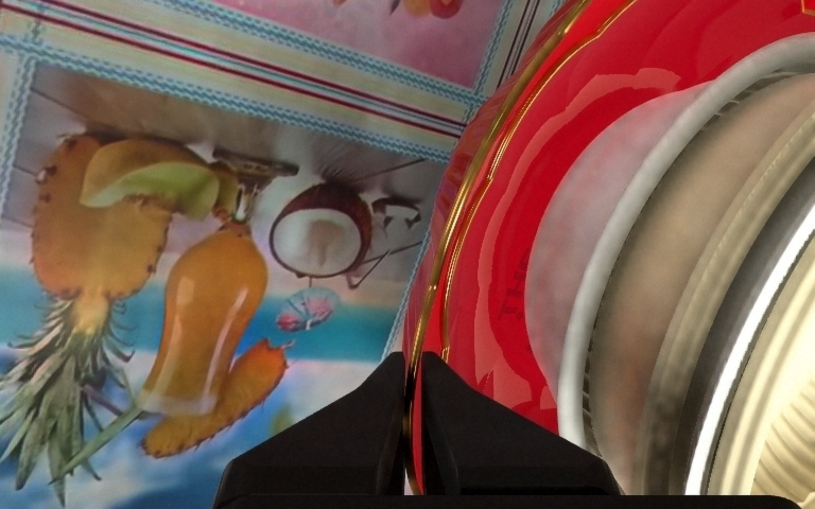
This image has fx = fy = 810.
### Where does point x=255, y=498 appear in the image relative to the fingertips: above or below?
In the image, point x=255, y=498 is below the fingertips.

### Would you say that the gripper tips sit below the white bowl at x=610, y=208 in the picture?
Yes.

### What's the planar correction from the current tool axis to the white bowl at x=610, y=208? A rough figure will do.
4 centimeters to the right and 3 centimeters up, then it's aligned.

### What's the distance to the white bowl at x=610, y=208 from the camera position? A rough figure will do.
About 18 centimeters.

